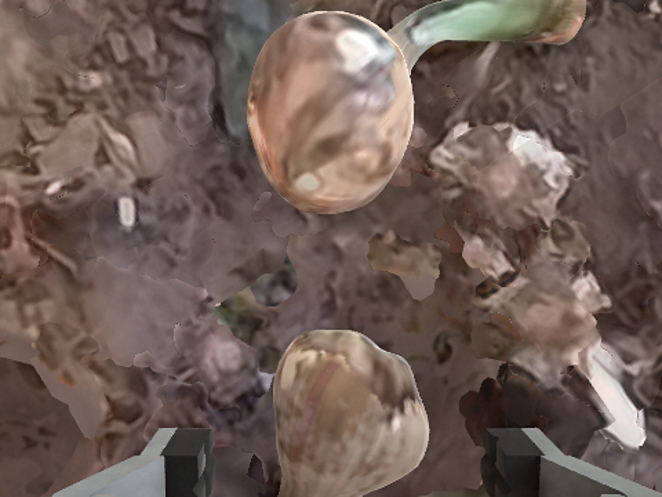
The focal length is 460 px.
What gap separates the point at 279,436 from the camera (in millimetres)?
139

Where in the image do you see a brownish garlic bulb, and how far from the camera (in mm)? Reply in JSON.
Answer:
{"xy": [350, 436], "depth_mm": 129}

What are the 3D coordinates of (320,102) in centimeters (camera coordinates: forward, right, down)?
(11.6, -0.3, -3.6)

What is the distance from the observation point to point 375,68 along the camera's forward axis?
0.12 meters

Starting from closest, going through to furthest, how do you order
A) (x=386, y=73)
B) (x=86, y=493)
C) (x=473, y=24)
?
(x=86, y=493) → (x=386, y=73) → (x=473, y=24)

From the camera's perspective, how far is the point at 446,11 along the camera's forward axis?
0.451 feet

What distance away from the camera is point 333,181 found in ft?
0.40

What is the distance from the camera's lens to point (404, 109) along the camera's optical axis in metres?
0.12

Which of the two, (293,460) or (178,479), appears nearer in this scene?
(178,479)

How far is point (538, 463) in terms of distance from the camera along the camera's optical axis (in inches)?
4.53

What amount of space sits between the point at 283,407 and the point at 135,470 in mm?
44

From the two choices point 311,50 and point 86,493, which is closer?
point 86,493

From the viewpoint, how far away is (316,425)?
129 millimetres

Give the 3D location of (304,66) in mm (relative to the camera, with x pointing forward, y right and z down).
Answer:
(118, -7, -46)

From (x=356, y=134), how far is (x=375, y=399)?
0.240ft

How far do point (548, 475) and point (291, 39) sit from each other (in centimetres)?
12.7

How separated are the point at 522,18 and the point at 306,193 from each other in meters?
0.09

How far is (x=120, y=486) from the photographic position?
4.00 inches
